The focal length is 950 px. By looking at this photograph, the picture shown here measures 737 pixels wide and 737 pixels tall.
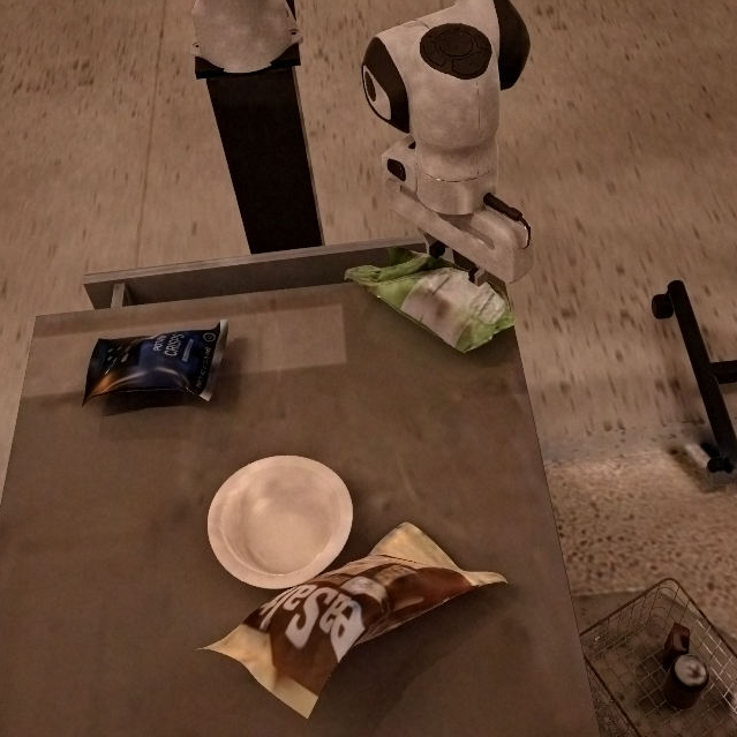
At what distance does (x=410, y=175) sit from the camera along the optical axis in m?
1.013

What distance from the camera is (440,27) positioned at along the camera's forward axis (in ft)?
2.974

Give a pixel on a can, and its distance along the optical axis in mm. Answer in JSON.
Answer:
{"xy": [678, 687], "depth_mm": 1648}

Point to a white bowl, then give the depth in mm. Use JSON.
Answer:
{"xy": [250, 533], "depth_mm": 1017}

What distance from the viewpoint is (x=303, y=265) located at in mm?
1455

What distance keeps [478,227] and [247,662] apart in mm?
500

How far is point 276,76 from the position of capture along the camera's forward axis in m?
1.534

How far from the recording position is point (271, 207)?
175.2 centimetres

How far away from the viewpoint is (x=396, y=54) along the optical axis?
3.110 feet

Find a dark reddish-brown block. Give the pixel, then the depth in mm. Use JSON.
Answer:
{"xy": [677, 633], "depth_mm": 1696}

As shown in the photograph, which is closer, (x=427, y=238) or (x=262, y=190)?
(x=427, y=238)

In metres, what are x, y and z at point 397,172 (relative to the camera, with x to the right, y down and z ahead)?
(0.032, -0.215, 1.037)

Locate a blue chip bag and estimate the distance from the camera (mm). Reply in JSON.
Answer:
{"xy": [179, 350], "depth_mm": 1096}

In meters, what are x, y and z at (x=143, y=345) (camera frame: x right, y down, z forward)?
(-0.262, -0.027, 1.102)

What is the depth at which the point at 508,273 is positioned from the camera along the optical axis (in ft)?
3.349

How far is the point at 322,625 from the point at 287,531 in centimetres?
20.7

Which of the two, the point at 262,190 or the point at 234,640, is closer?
the point at 234,640

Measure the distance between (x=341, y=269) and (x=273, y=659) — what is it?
30.08 inches

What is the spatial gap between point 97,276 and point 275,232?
1.433ft

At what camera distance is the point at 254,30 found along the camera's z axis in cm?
148.1

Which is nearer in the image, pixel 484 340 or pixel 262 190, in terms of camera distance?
pixel 484 340

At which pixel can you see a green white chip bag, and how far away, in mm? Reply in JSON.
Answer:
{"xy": [420, 281], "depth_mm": 1137}
